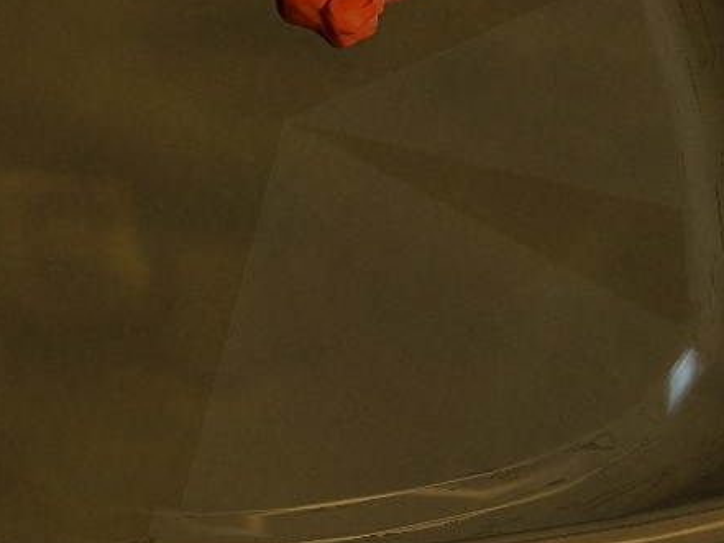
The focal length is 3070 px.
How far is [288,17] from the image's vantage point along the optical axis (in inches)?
12.99

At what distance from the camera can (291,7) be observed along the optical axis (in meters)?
0.328

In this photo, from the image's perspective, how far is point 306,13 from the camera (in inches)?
12.93

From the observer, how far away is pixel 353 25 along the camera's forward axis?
12.87 inches
